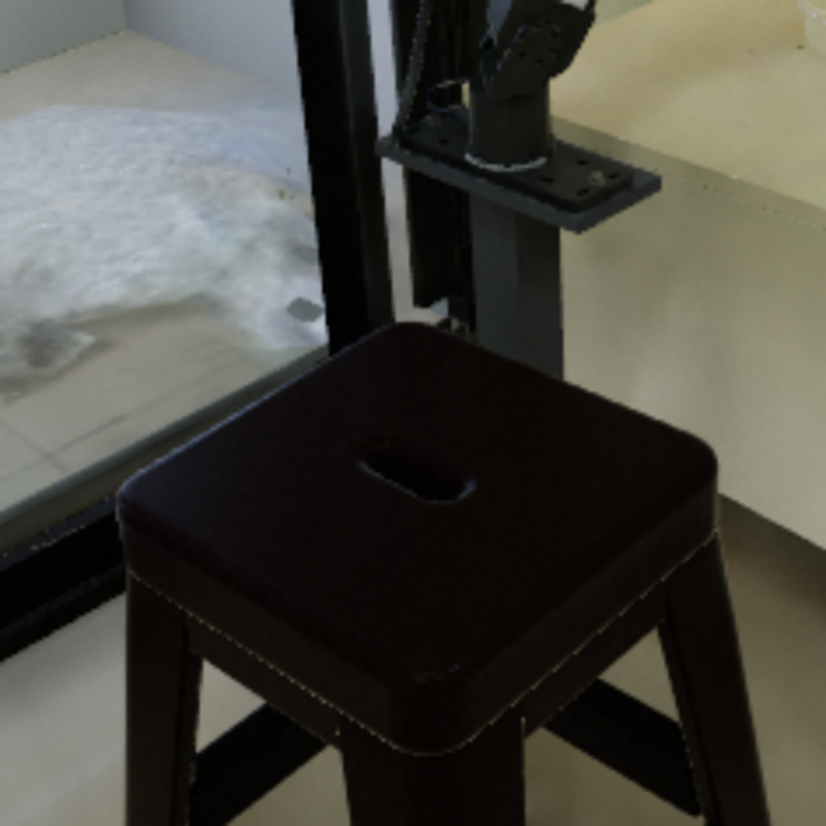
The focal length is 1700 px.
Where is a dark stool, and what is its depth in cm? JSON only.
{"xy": [397, 607], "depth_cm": 90.6}
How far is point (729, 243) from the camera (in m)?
1.341
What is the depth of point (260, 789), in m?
1.231
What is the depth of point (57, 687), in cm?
151.6
